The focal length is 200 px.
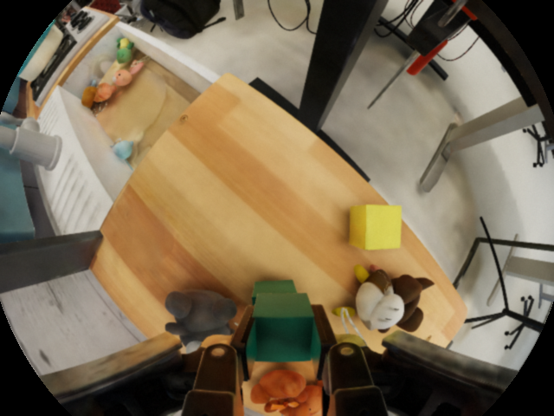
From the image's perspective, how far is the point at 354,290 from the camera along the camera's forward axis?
147 mm

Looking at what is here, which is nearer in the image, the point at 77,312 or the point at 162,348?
the point at 162,348

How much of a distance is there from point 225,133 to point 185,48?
1.05 metres

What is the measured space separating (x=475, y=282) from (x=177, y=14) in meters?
2.23

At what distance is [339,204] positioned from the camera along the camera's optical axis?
14.9cm

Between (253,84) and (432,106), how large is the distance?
3.001 feet

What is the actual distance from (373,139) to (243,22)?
2.969 ft

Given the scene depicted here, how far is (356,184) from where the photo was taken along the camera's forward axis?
15.0 centimetres

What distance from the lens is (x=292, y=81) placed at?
73.2 centimetres

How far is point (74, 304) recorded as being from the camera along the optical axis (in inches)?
3.81

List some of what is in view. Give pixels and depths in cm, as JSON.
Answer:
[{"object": "yellow block", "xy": [387, 221], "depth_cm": 11.9}, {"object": "green block", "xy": [286, 330], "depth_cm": 8.2}]

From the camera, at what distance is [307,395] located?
4.70 inches

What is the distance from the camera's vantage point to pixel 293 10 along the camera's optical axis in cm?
74.6

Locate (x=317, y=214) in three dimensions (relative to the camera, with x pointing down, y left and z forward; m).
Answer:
(0.005, -0.030, 0.148)

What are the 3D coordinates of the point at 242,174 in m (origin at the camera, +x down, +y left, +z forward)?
(-0.025, 0.026, 0.148)

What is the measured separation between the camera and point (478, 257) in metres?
0.72

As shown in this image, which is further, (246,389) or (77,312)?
(246,389)

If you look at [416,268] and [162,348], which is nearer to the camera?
[162,348]
